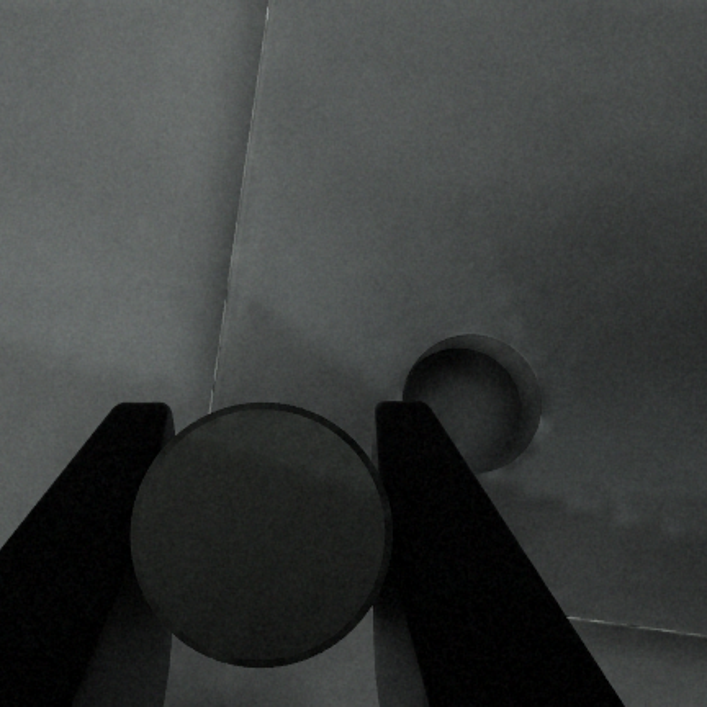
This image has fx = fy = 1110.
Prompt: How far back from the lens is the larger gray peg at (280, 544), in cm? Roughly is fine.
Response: 7 cm or so.

